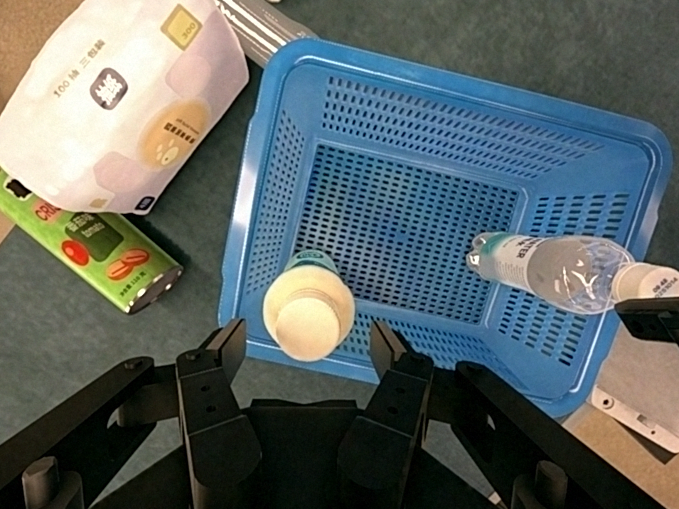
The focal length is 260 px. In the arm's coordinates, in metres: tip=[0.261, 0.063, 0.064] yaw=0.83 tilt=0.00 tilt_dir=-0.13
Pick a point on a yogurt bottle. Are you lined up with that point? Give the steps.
Yogurt bottle: at (306, 276)
Spot straight below the gripper: (308, 330)
Error right in the image ≈ -0.002 m
Error up in the image ≈ 0.026 m
Image right, in the arm's axes = (cos(yaw), sin(yaw)) = (cos(0.83), sin(0.83)) = (0.675, 0.738)
Image up, in the arm's axes = (-sin(yaw), cos(yaw)) = (-0.738, 0.675)
Move = error right · image right + error up · image up = -0.002 · (0.675, 0.738) + 0.026 · (-0.738, 0.675) = (-0.021, 0.016) m
Target = tip + move = (0.261, 0.063) + (-0.021, 0.016) = (0.240, 0.079) m
Length of the move = √((-0.021)² + 0.016²) = 0.026 m
Lined up (within 0.02 m)? 0.026 ≥ 0.02, so no
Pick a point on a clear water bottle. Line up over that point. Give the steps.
Clear water bottle: at (539, 262)
Spot straight below the gripper: (308, 330)
Error right in the image ≈ 0.184 m
Error up in the image ≈ 0.031 m
Image right, in the arm's axes = (cos(yaw), sin(yaw)) = (cos(0.83), sin(0.83)) = (0.675, 0.738)
Image up, in the arm's axes = (-sin(yaw), cos(yaw)) = (-0.738, 0.675)
Move = error right · image right + error up · image up = 0.184 · (0.675, 0.738) + 0.031 · (-0.738, 0.675) = (0.101, 0.157) m
Target = tip + move = (0.261, 0.063) + (0.101, 0.157) = (0.362, 0.220) m
Length of the move = √(0.101² + 0.157²) = 0.187 m
Lined up to begin with (within 0.02 m)? 0.187 ≥ 0.02, so no
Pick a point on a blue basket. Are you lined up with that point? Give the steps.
Blue basket: at (306, 83)
Spot straight below the gripper: (308, 330)
Error right in the image ≈ -0.007 m
Error up in the image ≈ 0.179 m
Image right, in the arm's axes = (cos(yaw), sin(yaw)) = (cos(0.83), sin(0.83)) = (0.675, 0.738)
Image up, in the arm's axes = (-sin(yaw), cos(yaw)) = (-0.738, 0.675)
Move = error right · image right + error up · image up = -0.007 · (0.675, 0.738) + 0.179 · (-0.738, 0.675) = (-0.137, 0.116) m
Target = tip + move = (0.261, 0.063) + (-0.137, 0.116) = (0.124, 0.179) m
Length of the move = √((-0.137)² + 0.116²) = 0.180 m
Lined up (within 0.02 m)? 0.180 ≥ 0.02, so no
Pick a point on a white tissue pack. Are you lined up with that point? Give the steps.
White tissue pack: at (97, 123)
Spot straight below the gripper: (308, 330)
Error right in the image ≈ -0.163 m
Error up in the image ≈ 0.133 m
Image right, in the arm's axes = (cos(yaw), sin(yaw)) = (cos(0.83), sin(0.83)) = (0.675, 0.738)
Image up, in the arm's axes = (-sin(yaw), cos(yaw)) = (-0.738, 0.675)
Move = error right · image right + error up · image up = -0.163 · (0.675, 0.738) + 0.133 · (-0.738, 0.675) = (-0.208, -0.031) m
Target = tip + move = (0.261, 0.063) + (-0.208, -0.031) = (0.053, 0.032) m
Length of the move = √((-0.208)² + (-0.031)²) = 0.210 m
Lined up (within 0.02 m)? 0.210 ≥ 0.02, so no
